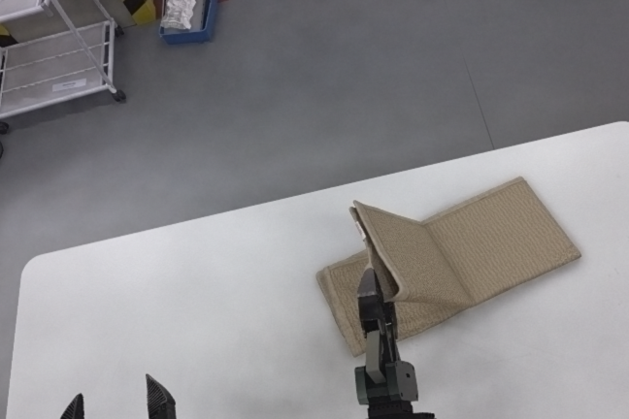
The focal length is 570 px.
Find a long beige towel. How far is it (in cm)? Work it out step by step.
Location: (479, 245)
Edge pixels: (324, 296), (536, 196)
Size in pixels = sqrt((536 - 324)^2 + (296 - 196)^2) = 234 px
Physical size: about 39.5 cm
Distance from the camera = focal length * physical size / size in pixels = 570 * 39.5 / 234 = 96.2 cm
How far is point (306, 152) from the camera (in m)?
2.08
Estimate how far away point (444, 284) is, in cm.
84.8
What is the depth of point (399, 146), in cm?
201.7
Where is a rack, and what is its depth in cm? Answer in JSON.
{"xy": [79, 84], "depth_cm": 236.2}
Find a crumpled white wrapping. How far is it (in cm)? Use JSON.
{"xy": [179, 15], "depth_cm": 243.0}
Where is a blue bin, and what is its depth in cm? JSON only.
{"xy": [177, 38], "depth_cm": 243.8}
